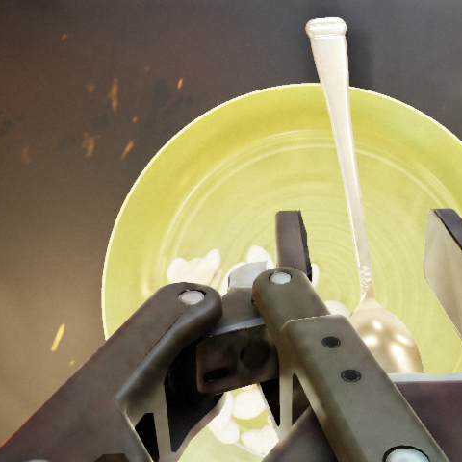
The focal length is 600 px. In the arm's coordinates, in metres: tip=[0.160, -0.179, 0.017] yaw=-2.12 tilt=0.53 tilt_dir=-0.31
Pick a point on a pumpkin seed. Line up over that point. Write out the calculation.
Pumpkin seed: at (253, 400)
Going straight down, the gripper lands at: (351, 253)
Gap right in the picture: about -0.046 m
Gap up in the picture: about -0.066 m
Picture right, in the arm's axes = (cos(yaw), sin(yaw)) = (cos(-2.12), sin(-2.12)) = (-0.522, -0.853)
Picture up, in the arm's axes = (-sin(yaw), cos(yaw)) = (0.853, -0.522)
Move = gap right * picture right + gap up * picture up = -0.046 * (-0.522, -0.853) + (-0.066) * (0.853, -0.522) = (-0.032, 0.074) m
Target = tip + move = (0.160, -0.179) + (-0.032, 0.074) = (0.128, -0.105) m
Distance to move = sqrt((-0.032)^2 + 0.074^2) = 0.081 m
Lined up before moving (within 0.02 m)? 0.081 >= 0.02, so no
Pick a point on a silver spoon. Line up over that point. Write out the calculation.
Silver spoon: at (370, 327)
Going straight down, the gripper lands at: (351, 253)
Gap right in the picture: about 0.007 m
Gap up in the picture: about -0.034 m
Picture right, in the arm's axes = (cos(yaw), sin(yaw)) = (cos(-2.12), sin(-2.12)) = (-0.522, -0.853)
Picture up, in the arm's axes = (-sin(yaw), cos(yaw)) = (0.853, -0.522)
Move = gap right * picture right + gap up * picture up = 0.007 * (-0.522, -0.853) + (-0.034) * (0.853, -0.522) = (-0.033, 0.012) m
Target = tip + move = (0.160, -0.179) + (-0.033, 0.012) = (0.127, -0.167) m
Distance to move = sqrt((-0.033)^2 + 0.012^2) = 0.035 m
Lined up before moving (within 0.02 m)? 0.035 >= 0.02, so no
